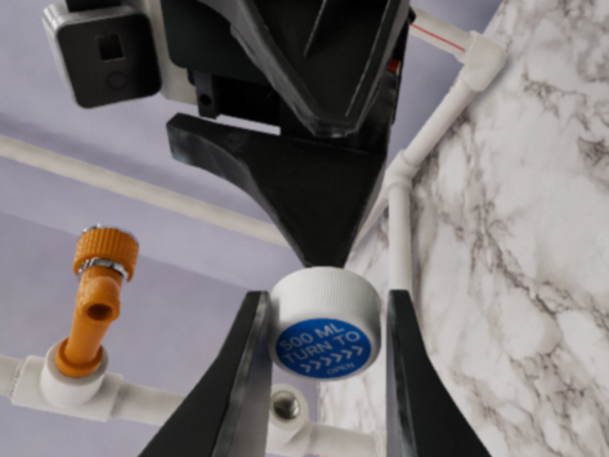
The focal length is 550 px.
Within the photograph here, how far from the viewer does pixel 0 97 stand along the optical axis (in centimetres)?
77.5

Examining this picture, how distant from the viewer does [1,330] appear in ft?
2.319

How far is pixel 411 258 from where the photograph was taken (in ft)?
2.100

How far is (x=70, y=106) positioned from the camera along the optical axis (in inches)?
30.77

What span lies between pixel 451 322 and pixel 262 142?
333 mm

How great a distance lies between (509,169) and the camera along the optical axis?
0.503 m

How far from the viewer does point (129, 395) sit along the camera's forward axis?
0.406m

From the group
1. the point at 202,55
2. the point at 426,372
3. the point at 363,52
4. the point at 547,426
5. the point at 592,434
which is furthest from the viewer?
the point at 547,426

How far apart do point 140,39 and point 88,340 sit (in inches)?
7.31

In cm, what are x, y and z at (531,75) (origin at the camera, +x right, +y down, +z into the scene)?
(22.2, -15.0, 52.3)

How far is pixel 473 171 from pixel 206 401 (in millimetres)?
506

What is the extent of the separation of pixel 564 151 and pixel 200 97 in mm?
310

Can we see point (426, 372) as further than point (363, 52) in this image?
No

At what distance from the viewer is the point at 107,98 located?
0.885 ft

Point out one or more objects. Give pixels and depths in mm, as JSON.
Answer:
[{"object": "white bottle cap", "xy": [309, 316], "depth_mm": 133}]

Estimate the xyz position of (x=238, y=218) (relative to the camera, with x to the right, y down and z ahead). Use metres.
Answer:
(-0.092, -0.015, 0.796)

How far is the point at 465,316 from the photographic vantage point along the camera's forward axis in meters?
0.490

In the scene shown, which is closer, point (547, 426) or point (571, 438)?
point (571, 438)
